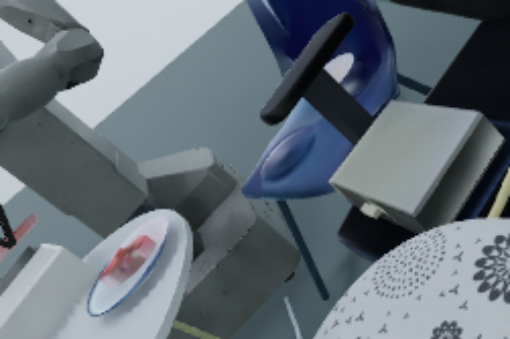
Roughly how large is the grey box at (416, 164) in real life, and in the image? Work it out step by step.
Actual size ≈ 20.2 cm
Edges: (380, 216), (458, 107)
Apparent size = sqrt((458 - 380)^2 + (216 - 107)^2) = 134 px
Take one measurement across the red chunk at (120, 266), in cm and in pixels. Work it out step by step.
Actual size ≈ 9.1 cm
Edges: (106, 285), (147, 235)
Apparent size = sqrt((147 - 106)^2 + (285 - 235)^2) = 65 px
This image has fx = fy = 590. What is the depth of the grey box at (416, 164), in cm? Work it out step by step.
Distance = focal length * actual size / apparent size = 590 * 20.2 / 134 = 88.9 cm
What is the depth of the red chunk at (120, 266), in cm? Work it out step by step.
Distance = focal length * actual size / apparent size = 590 * 9.1 / 65 = 82.6 cm
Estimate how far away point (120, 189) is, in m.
1.586
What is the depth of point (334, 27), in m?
1.073
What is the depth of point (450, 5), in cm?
110.1
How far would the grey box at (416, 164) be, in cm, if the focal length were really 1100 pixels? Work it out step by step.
Distance = focal length * actual size / apparent size = 1100 * 20.2 / 134 = 165.8 cm
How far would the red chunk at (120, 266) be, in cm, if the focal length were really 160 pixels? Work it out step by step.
Distance = focal length * actual size / apparent size = 160 * 9.1 / 65 = 22.4 cm
